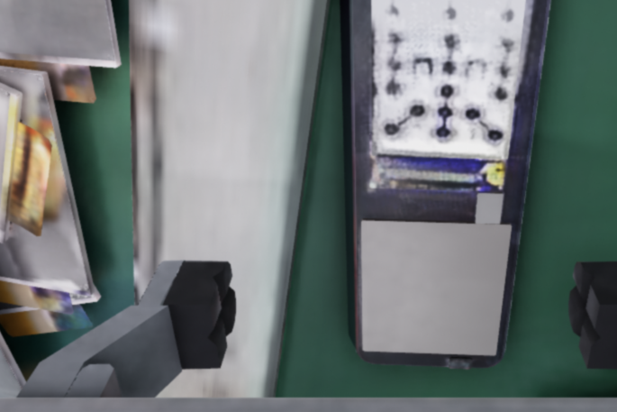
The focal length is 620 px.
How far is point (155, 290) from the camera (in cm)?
12.9
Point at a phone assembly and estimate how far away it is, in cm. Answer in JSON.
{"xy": [453, 137], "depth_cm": 16.4}
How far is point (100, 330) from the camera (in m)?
0.12
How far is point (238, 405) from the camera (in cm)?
9.3
